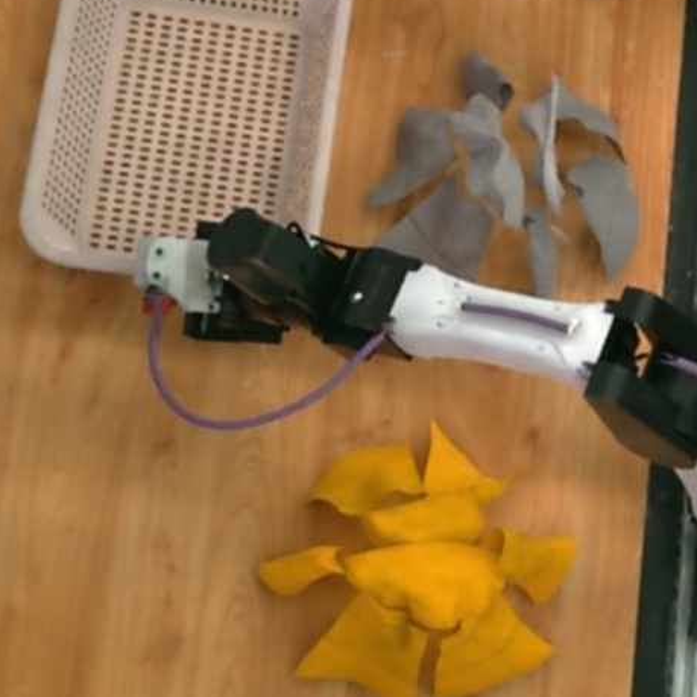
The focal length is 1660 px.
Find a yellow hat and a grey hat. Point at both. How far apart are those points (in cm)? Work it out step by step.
Yellow hat: pixel (442, 568), depth ≈ 140.4 cm
Grey hat: pixel (492, 88), depth ≈ 158.1 cm
Gap across the image ≈ 43.6 cm
Depth gap = 158.1 - 140.4 = 17.7 cm
Distance = √(gap across the image² + depth gap²) = √(43.6² + 17.7²) = 47.1 cm
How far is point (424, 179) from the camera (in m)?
1.576
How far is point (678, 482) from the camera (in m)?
1.617
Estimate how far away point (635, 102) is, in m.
1.709
